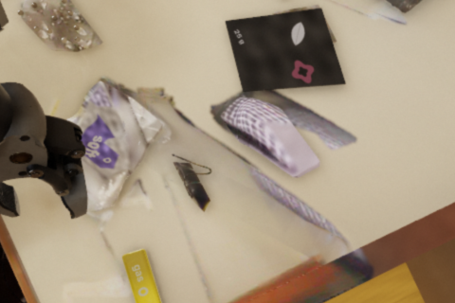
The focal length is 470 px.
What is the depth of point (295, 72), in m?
0.46
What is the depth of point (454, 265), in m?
0.99
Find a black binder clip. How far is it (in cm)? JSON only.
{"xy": [202, 199], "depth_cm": 43.6}
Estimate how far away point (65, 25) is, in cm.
44.0
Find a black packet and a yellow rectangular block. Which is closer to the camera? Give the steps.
Black packet: at (306, 49), depth ≈ 45.9 cm
Yellow rectangular block: at (147, 289), depth ≈ 41.6 cm
Compare the depths: 41.6 < 45.9
Answer: yellow rectangular block
